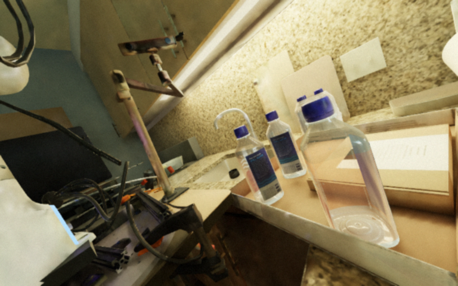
### How much is the width of the water bottle near [284, 158]? Give it in centimeters.
5.9cm

### Longest side of the water bottle near [284, 158] — how long? Give it in centimeters.
It comes to about 15.4cm.

### Need depth of the long flat block near [432, 102] from the camera. Give it in centimeters.
The depth is 40.1cm.

### What distance separates the water bottle near [284, 158] from the camera? Give it in centimeters.
It's roughly 36.2cm from the lens.

